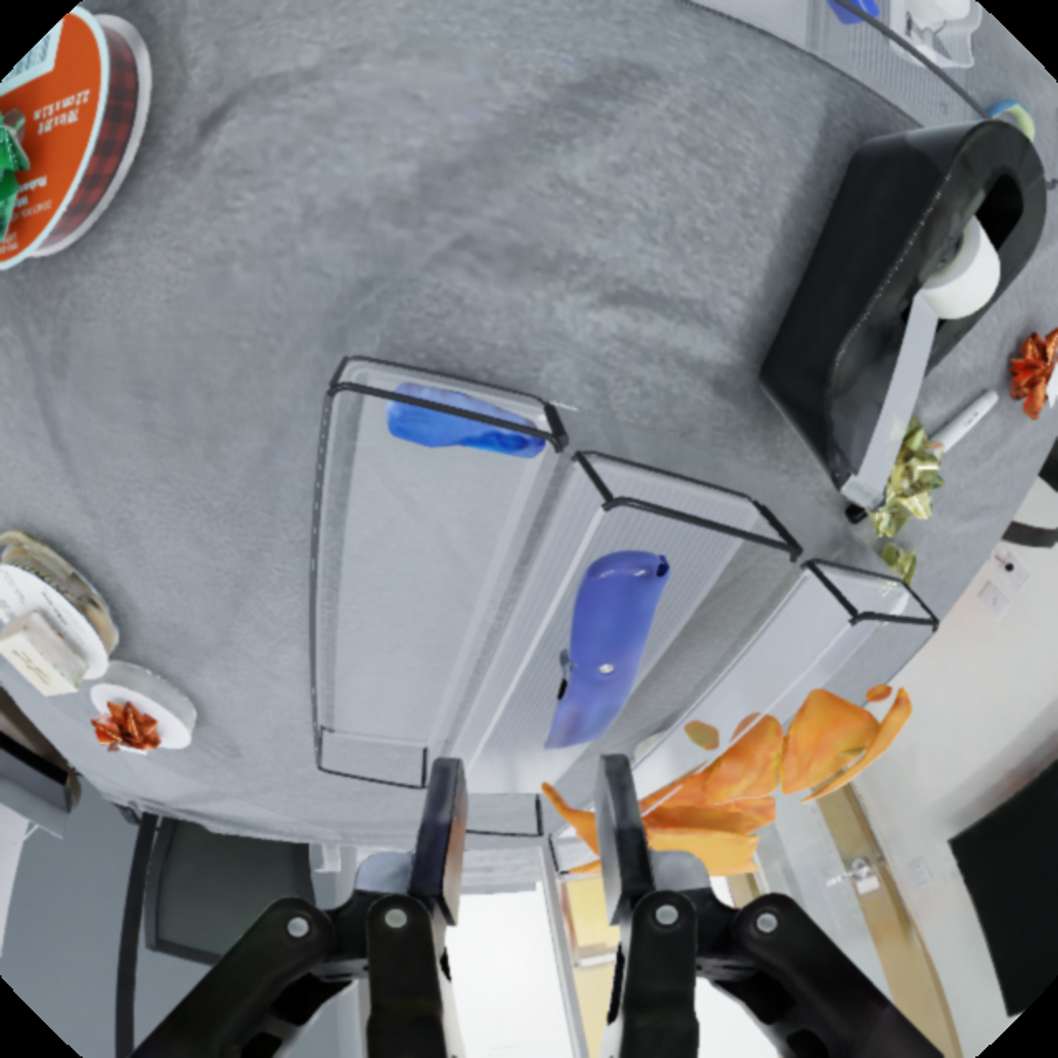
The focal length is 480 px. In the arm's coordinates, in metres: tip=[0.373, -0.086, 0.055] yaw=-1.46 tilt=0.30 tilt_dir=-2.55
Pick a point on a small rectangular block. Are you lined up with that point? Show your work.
Small rectangular block: pixel (47, 670)
Going straight down, the gripper lands at: (494, 528)
Error right in the picture ≈ -0.267 m
Error up in the picture ≈ -0.047 m
Picture right, in the arm's axes = (cos(yaw), sin(yaw)) = (cos(-1.46), sin(-1.46)) = (0.111, -0.994)
Picture up, in the arm's axes = (-sin(yaw), cos(yaw)) = (0.994, 0.111)
Move = error right × picture right + error up × picture up = -0.267 × (0.111, -0.994) + (-0.047) × (0.994, 0.111) = (-0.076, 0.260) m
Target = tip + move = (0.373, -0.086) + (-0.076, 0.260) = (0.297, 0.174) m
Distance to move = √((-0.076)² + 0.260²) = 0.271 m
Lined up (within 0.02 m)? 0.271 ≥ 0.02, so no
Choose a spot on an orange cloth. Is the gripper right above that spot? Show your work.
Orange cloth: pixel (711, 809)
Going straight down, the gripper lands at: (494, 528)
Error right in the picture ≈ 0.090 m
Error up in the picture ≈ -0.106 m
Picture right, in the arm's axes = (cos(yaw), sin(yaw)) = (cos(-1.46), sin(-1.46)) = (0.111, -0.994)
Picture up, in the arm's axes = (-sin(yaw), cos(yaw)) = (0.994, 0.111)
Move = error right × picture right + error up × picture up = 0.090 × (0.111, -0.994) + (-0.106) × (0.994, 0.111) = (-0.095, -0.101) m
Target = tip + move = (0.373, -0.086) + (-0.095, -0.101) = (0.278, -0.187) m
Distance to move = √((-0.095)² + (-0.101)²) = 0.139 m
Lined up (within 0.02 m)? 0.139 ≥ 0.02, so no
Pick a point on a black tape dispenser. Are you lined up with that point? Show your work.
Black tape dispenser: pixel (896, 227)
Going straight down, the gripper lands at: (494, 528)
Error right in the picture ≈ 0.130 m
Error up in the picture ≈ 0.135 m
Picture right, in the arm's axes = (cos(yaw), sin(yaw)) = (cos(-1.46), sin(-1.46)) = (0.111, -0.994)
Picture up, in the arm's axes = (-sin(yaw), cos(yaw)) = (0.994, 0.111)
Move = error right × picture right + error up × picture up = 0.130 × (0.111, -0.994) + 0.135 × (0.994, 0.111) = (0.149, -0.114) m
Target = tip + move = (0.373, -0.086) + (0.149, -0.114) = (0.522, -0.200) m
Distance to move = √(0.149² + (-0.114)²) = 0.188 m
Lined up (within 0.02 m)? 0.188 ≥ 0.02, so no
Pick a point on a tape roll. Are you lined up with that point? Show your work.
Tape roll: pixel (953, 295)
Going straight down, the gripper lands at: (494, 528)
Error right in the picture ≈ 0.148 m
Error up in the picture ≈ 0.119 m
Picture right, in the arm's axes = (cos(yaw), sin(yaw)) = (cos(-1.46), sin(-1.46)) = (0.111, -0.994)
Picture up, in the arm's axes = (-sin(yaw), cos(yaw)) = (0.994, 0.111)
Move = error right × picture right + error up × picture up = 0.148 × (0.111, -0.994) + 0.119 × (0.994, 0.111) = (0.135, -0.134) m
Target = tip + move = (0.373, -0.086) + (0.135, -0.134) = (0.508, -0.220) m
Distance to move = √(0.135² + (-0.134)²) = 0.190 m
Lined up (within 0.02 m)? 0.190 ≥ 0.02, so no
